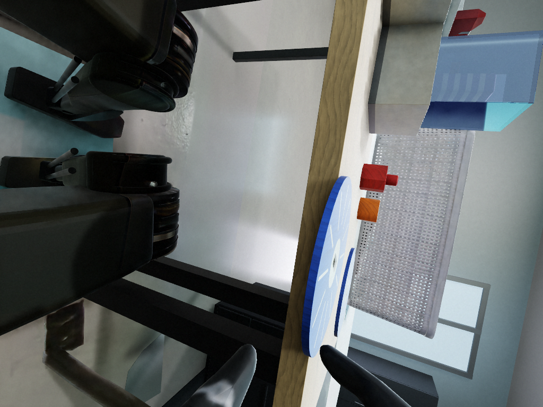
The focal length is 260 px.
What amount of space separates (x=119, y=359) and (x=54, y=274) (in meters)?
1.00

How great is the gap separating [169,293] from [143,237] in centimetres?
99.3

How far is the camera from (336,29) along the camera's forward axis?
15.2cm

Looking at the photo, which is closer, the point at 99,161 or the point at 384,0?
the point at 384,0

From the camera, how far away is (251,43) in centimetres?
143.4

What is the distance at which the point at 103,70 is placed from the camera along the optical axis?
10.76 inches

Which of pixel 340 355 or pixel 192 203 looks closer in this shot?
pixel 340 355

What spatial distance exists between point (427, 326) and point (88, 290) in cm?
43.6

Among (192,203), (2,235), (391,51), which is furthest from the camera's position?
(192,203)

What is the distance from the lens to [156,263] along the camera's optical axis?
0.45 meters

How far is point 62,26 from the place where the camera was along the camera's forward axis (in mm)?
243

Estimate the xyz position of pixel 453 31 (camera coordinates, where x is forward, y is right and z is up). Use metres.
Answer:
(0.232, 0.160, 0.151)

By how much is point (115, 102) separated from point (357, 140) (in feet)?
1.11

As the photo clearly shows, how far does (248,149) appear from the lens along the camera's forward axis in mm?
1603

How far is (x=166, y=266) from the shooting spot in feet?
1.44

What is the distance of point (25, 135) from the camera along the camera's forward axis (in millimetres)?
585

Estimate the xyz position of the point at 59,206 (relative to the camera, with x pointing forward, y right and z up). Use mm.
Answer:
(215, -173, -2)

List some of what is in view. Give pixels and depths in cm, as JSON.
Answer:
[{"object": "disc", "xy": [312, 334], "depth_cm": 13.4}, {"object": "grey container", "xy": [377, 294], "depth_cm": 42.4}, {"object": "grey box", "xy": [410, 91], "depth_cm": 21.4}, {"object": "knob", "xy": [377, 174], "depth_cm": 28.6}]
